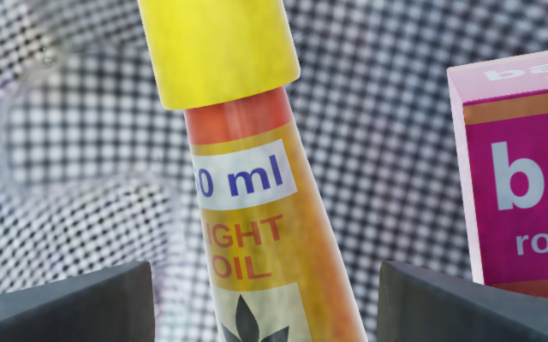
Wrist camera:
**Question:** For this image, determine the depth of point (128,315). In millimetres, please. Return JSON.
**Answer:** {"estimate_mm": 83}

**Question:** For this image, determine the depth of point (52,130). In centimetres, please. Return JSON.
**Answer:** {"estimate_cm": 14.7}

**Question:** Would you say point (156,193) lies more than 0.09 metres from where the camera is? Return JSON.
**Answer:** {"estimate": true}

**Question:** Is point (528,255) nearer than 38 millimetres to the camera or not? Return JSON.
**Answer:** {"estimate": false}

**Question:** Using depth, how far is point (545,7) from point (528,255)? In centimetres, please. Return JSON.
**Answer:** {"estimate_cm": 7.0}

